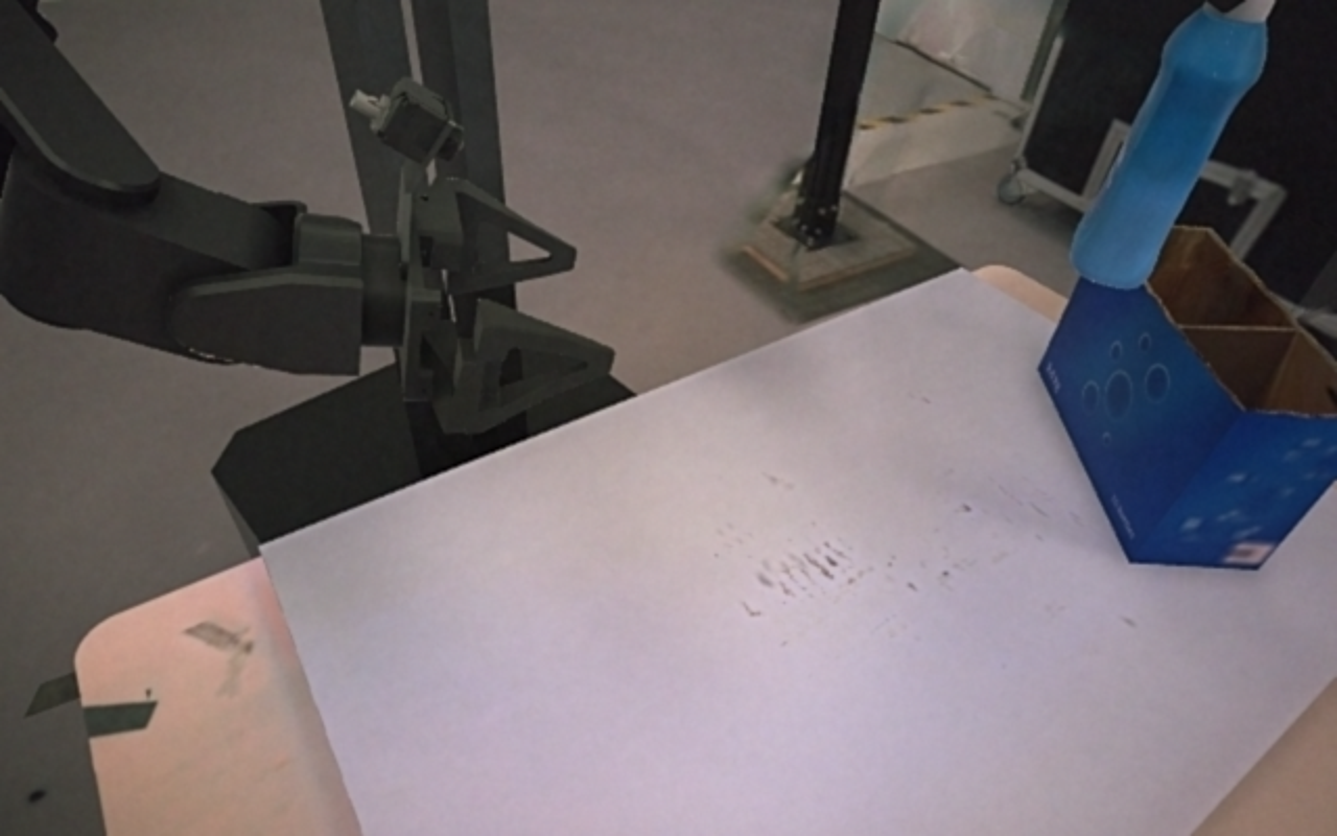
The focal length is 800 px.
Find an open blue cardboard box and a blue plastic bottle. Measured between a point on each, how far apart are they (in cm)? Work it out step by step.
Open blue cardboard box: at (1137, 391), depth: about 62.3 cm
Blue plastic bottle: at (1231, 61), depth: about 45.3 cm
Gap across the image: about 18.7 cm
Depth gap = 62.3 - 45.3 = 17.0 cm
Distance = sqrt(gap across the image^2 + depth gap^2) = sqrt(18.7^2 + 17.0^2) = 25.3 cm
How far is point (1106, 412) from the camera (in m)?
0.666
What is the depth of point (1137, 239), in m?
0.521
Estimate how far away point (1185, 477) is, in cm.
56.4
